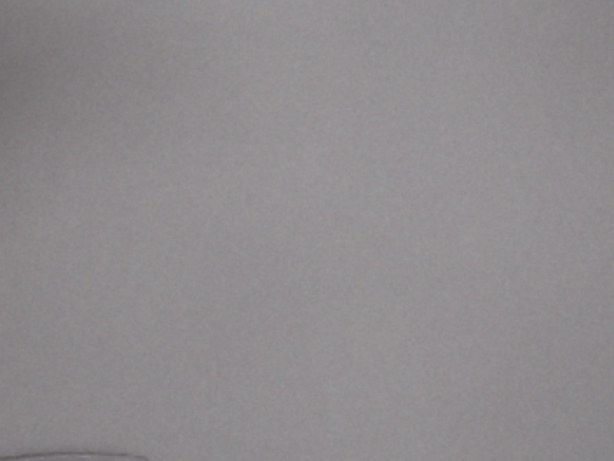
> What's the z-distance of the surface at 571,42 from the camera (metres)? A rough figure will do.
around 0.38 m
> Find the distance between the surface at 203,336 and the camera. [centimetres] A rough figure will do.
around 37 cm
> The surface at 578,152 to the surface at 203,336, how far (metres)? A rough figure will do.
around 0.20 m
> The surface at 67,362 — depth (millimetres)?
around 359 mm
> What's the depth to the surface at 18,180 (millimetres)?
around 326 mm
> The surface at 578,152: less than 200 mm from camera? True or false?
false
